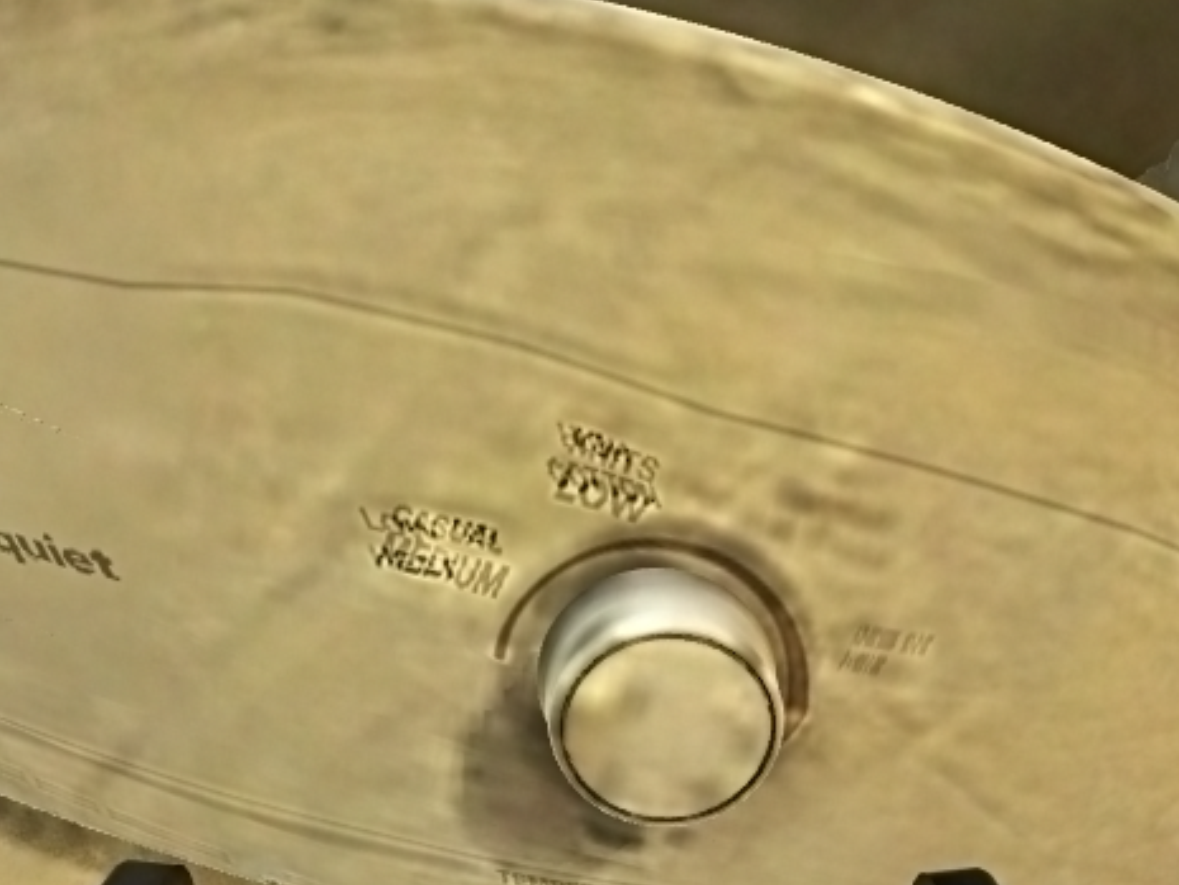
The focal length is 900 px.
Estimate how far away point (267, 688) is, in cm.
14.5
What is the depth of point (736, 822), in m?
0.15
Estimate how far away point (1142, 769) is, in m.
0.15
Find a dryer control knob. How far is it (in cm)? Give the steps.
Position in the image: (701, 691)
Edges: (634, 570), (685, 823)
Span in the image = √((685 − 634)² + (823 − 570)²) = 258 px
Real span ≈ 3.9 cm
Distance from the camera = focal length × real span / span in the image = 900 × 3.9 / 258 = 13.6 cm
